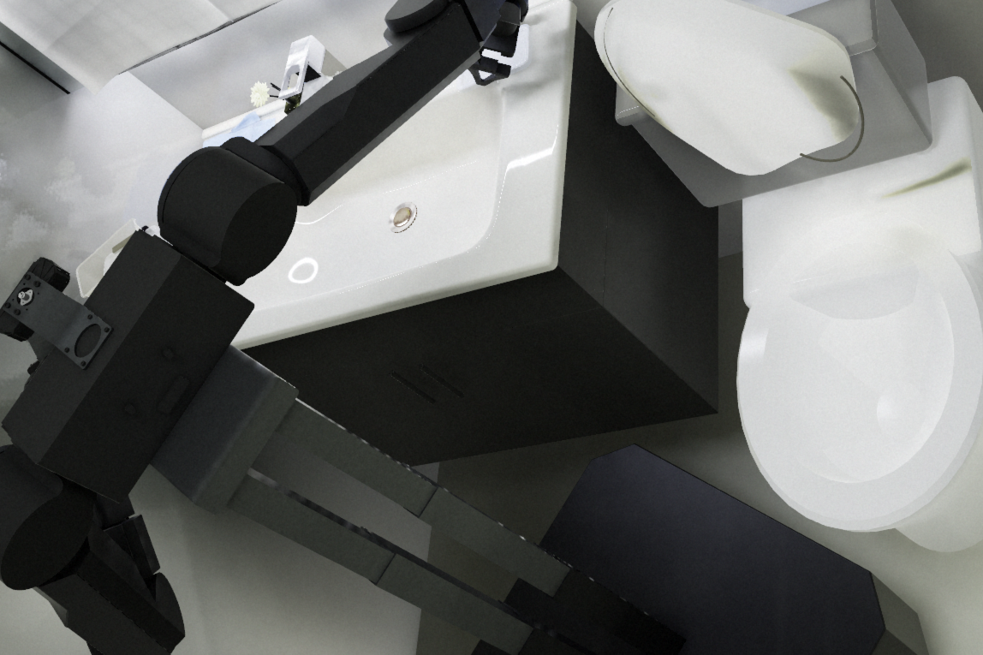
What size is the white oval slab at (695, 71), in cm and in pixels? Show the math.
Physical size ≈ 40.2 cm
Edge pixels: (594, 36), (855, 126)
Size in pixels = √((855 − 594)² + (126 − 36)²) = 276 px
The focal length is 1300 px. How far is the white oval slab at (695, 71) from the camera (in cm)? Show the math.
Distance = focal length × physical size ÷ size in pixels = 1300 × 40.2 ÷ 276 = 189.3 cm
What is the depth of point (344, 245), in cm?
226.9
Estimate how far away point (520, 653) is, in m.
1.77
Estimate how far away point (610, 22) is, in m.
1.84
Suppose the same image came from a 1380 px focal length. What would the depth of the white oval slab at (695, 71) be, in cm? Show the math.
Distance = focal length × physical size ÷ size in pixels = 1380 × 40.2 ÷ 276 = 201.0 cm
